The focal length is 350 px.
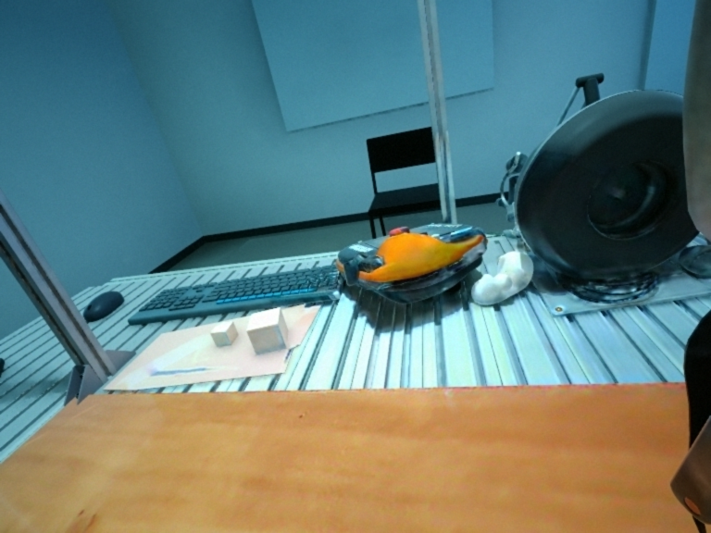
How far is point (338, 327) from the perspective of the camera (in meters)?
0.567

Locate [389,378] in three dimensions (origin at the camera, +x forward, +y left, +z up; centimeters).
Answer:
(44.0, -4.3, -14.3)

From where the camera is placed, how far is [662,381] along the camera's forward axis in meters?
0.370

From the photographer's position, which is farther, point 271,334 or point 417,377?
point 271,334

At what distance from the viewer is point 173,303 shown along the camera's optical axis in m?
0.746

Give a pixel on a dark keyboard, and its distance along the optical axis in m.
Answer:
[318, 280], 0.690 m

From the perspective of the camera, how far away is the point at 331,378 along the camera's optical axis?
461 millimetres

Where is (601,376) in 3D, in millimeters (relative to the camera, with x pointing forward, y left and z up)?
(380, -270, -120)

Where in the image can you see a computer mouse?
(108,302)

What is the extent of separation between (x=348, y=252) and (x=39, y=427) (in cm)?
53.4

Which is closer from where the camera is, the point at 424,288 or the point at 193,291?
the point at 424,288

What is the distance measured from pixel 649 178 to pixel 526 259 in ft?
0.624

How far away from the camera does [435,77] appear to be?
2.090ft

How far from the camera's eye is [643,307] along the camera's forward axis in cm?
47.0

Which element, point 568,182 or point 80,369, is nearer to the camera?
point 568,182

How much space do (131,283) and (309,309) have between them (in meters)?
0.631

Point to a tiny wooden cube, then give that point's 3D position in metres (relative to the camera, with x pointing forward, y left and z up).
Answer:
[226,335], at (0.567, 0.211, -0.113)

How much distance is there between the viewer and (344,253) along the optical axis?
66.6cm

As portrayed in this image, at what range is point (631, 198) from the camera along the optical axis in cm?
50.1

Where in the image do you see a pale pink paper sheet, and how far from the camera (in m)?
(163, 354), 0.593 m

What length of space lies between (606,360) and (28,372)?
926 mm

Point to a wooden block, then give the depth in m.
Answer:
(274,326), 0.519 m
